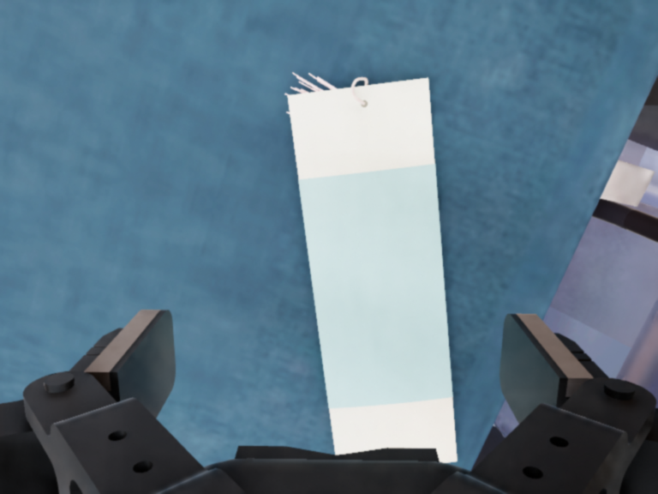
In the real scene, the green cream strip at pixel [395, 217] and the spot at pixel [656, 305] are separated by 0.295 m, point to point.
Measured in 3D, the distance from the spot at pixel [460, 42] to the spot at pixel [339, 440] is 0.221 m.
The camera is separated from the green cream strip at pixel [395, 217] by 0.294 m.
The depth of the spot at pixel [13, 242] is 0.308 m.
